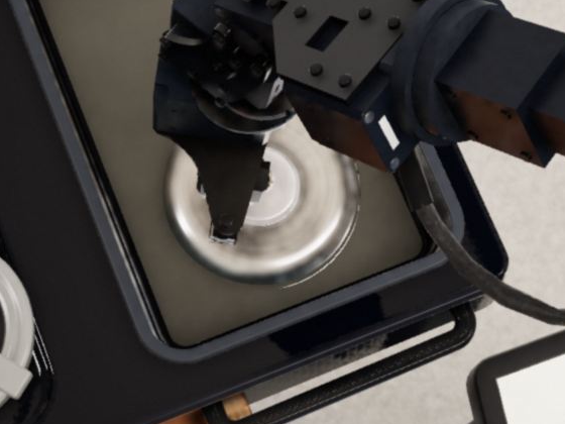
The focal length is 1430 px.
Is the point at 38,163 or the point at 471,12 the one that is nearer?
the point at 471,12

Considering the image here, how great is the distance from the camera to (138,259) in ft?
2.158

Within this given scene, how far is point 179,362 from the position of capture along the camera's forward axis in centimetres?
60.8

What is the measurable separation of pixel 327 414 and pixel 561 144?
101.4 centimetres

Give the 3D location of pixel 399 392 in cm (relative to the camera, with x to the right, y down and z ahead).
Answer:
(11.4, 17.6, 140.0)

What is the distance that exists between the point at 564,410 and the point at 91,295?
23.0 centimetres

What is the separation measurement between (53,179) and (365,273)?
5.84 inches

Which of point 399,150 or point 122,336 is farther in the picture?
point 122,336

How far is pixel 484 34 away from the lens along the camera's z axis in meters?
0.413

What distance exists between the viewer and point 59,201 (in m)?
0.626

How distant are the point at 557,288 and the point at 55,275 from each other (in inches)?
35.36

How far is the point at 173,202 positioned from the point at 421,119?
0.838 feet

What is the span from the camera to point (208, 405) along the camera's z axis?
61.4cm

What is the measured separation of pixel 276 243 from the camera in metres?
0.654

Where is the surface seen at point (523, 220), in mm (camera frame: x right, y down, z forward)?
(244, 9, 1450)

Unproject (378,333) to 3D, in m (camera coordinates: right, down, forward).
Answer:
(0.041, 0.052, 0.616)

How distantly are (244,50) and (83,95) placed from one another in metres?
0.214

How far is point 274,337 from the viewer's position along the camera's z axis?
61.4 cm

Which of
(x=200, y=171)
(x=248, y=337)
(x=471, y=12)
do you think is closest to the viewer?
(x=471, y=12)

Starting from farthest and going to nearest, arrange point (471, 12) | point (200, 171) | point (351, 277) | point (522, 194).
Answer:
point (522, 194), point (351, 277), point (200, 171), point (471, 12)

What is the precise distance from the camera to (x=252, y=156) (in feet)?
1.893

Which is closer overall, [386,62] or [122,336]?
[386,62]

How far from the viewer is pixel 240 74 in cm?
49.0
